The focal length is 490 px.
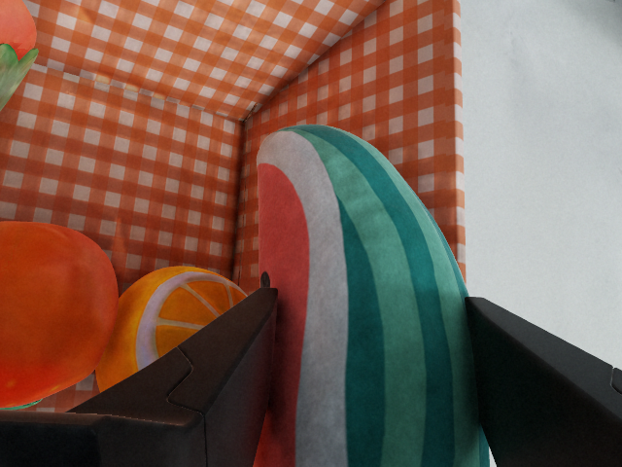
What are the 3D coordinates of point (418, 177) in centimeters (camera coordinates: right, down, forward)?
(3.2, -1.7, 14.8)

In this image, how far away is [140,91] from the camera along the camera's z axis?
0.620 feet

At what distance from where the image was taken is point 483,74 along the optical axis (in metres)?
0.33

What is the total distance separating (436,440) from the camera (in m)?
0.09

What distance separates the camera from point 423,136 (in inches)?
5.90

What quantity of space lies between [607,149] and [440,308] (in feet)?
1.29

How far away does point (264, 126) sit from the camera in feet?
0.67

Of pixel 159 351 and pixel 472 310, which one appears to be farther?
pixel 159 351

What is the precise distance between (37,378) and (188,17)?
119 millimetres

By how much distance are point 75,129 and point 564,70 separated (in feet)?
1.22

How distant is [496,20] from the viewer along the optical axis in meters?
0.35

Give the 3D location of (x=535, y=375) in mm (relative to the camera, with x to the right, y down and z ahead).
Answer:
(34, 22, 76)

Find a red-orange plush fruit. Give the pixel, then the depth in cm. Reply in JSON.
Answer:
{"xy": [48, 326], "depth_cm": 11.7}

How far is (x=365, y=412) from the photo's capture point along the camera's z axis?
83mm

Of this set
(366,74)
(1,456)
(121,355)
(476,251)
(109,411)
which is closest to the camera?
(1,456)

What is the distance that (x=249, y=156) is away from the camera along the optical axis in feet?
0.68

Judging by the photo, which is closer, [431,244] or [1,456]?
[1,456]

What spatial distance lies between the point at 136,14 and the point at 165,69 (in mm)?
24
